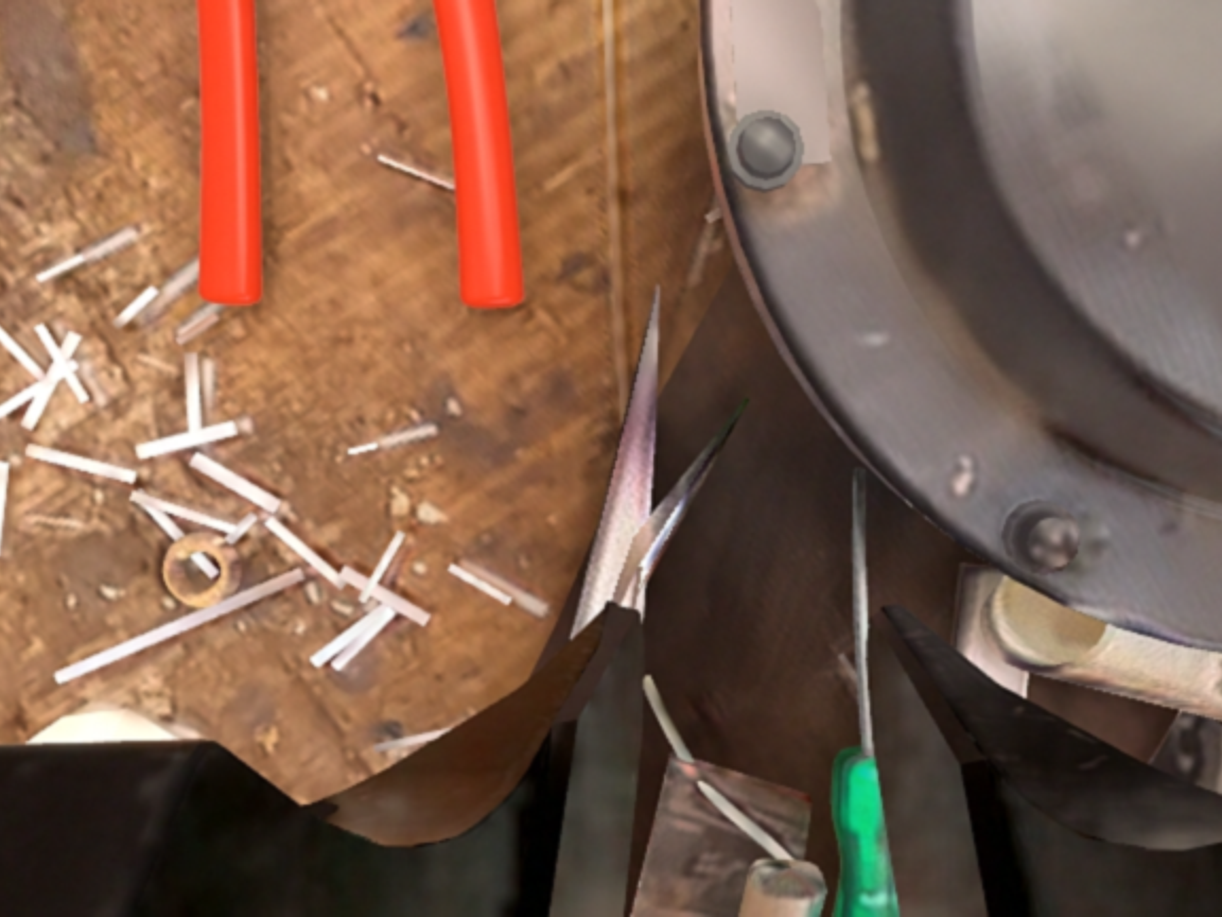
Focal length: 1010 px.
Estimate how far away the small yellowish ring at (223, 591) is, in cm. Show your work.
Physical span ≈ 1.4 cm
Opposite edges: (163, 569), (241, 569)
Span in pixels = 241 - 163 = 78 px
Distance = focal length * physical span / span in pixels = 1010 * 1.4 / 78 = 18.1 cm
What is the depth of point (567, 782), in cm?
8.9
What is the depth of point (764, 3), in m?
0.135
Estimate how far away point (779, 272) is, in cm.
14.1
